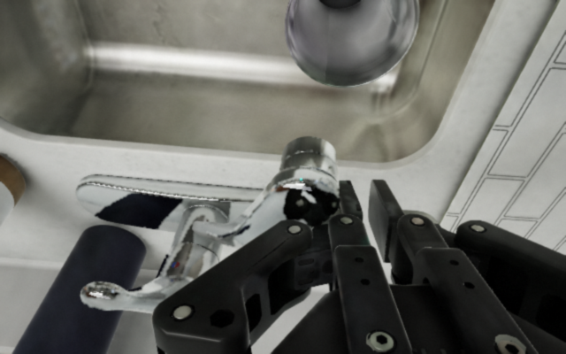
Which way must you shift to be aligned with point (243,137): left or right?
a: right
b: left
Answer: b
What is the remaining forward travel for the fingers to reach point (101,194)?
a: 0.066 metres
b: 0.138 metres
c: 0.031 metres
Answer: b
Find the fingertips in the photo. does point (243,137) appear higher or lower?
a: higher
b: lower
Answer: a
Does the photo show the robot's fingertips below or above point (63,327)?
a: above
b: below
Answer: a
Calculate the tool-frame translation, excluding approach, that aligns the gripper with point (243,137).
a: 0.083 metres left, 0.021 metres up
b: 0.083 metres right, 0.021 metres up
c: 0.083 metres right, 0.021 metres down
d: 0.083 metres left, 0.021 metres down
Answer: d
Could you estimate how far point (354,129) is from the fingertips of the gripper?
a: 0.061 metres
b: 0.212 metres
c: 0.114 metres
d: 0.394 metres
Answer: b
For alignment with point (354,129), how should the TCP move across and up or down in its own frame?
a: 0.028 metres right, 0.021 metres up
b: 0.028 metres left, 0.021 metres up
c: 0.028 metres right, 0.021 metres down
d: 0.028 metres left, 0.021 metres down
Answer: c
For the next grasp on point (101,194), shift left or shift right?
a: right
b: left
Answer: b
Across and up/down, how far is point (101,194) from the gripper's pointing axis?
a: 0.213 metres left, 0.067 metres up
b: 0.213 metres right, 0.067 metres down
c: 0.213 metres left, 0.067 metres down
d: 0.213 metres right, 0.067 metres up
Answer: c
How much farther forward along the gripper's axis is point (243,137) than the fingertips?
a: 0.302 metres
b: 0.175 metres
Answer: b
